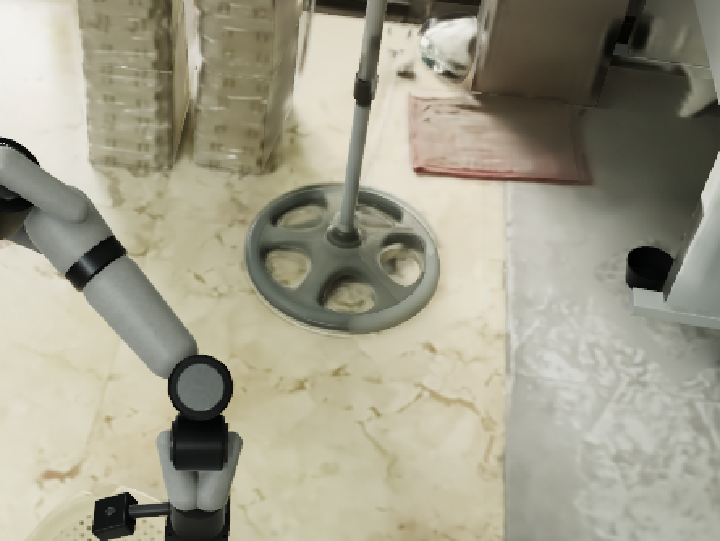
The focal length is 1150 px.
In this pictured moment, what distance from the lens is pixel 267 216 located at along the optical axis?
2.811 meters

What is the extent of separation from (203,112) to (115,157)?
0.271m

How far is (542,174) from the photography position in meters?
3.053

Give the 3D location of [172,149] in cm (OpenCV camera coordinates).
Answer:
(-47.7, -30.6, 288.3)

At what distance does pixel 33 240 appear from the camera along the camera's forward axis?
1.119 metres

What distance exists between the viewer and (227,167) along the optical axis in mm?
2952

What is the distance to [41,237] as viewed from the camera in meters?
1.106

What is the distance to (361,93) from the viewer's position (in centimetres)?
238.5

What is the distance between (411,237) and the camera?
2.808 m

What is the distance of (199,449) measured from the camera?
112.2 cm

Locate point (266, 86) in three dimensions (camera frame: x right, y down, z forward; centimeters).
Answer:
(-22.8, -44.1, 274.8)

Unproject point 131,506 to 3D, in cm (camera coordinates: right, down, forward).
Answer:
(-23.9, 24.5, 118.2)

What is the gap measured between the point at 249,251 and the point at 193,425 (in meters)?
1.608

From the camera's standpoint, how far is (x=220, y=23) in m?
2.637
